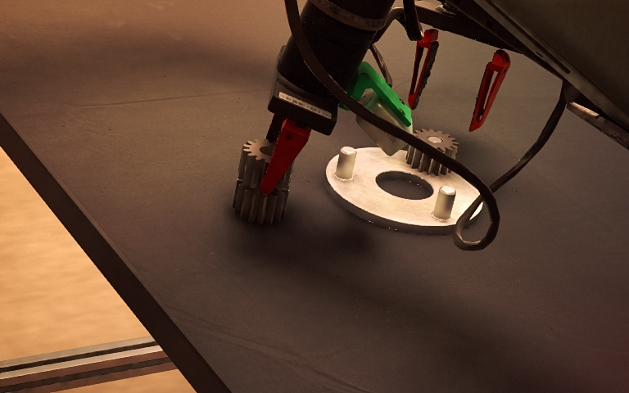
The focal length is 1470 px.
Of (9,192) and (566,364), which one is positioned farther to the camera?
(9,192)

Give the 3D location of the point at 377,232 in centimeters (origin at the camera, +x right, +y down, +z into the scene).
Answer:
(5.2, 2.9, 119.4)

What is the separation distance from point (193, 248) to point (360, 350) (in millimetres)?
164

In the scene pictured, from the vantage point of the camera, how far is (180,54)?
143.7 cm

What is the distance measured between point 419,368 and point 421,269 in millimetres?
139

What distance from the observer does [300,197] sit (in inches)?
48.07

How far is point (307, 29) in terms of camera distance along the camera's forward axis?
109.0cm

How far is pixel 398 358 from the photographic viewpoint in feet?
3.40

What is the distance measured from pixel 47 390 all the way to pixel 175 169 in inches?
34.58

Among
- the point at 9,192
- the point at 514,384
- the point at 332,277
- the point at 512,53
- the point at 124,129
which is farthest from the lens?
the point at 9,192

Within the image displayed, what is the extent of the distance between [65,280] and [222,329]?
172.0cm

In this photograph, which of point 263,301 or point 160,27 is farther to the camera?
point 160,27

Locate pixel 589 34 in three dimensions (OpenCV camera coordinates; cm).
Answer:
(14.5, -8.6, 77.8)

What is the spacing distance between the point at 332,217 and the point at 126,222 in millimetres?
174

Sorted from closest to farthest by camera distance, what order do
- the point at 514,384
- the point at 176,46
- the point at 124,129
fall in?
the point at 514,384, the point at 124,129, the point at 176,46

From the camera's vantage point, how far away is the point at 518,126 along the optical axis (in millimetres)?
1436

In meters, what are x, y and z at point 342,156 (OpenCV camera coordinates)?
(0.024, -0.033, 1.238)

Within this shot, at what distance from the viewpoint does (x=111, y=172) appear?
3.933 ft

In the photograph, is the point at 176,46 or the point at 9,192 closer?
the point at 176,46

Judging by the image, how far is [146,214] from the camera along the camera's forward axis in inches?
45.20

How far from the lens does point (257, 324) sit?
104.1cm

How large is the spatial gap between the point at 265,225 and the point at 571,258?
0.843ft

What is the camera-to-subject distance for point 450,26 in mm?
1242
